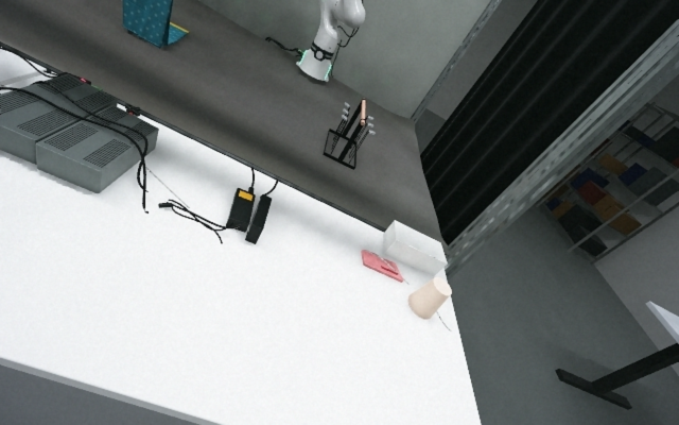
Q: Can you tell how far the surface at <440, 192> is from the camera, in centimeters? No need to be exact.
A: It's about 147 centimeters away.
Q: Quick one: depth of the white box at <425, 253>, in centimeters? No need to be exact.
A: Roughly 93 centimeters from the viewpoint.
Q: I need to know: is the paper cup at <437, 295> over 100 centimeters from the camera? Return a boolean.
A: false
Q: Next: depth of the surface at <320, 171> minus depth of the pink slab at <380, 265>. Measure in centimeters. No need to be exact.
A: Something like 21 centimeters.
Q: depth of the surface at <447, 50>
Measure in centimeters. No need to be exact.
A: Around 181 centimeters.
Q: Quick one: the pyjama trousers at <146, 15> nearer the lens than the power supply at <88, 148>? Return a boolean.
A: false
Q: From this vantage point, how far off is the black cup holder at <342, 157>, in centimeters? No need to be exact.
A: Roughly 118 centimeters.
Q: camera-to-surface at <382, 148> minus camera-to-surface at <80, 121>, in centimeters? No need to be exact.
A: Approximately 85 centimeters.
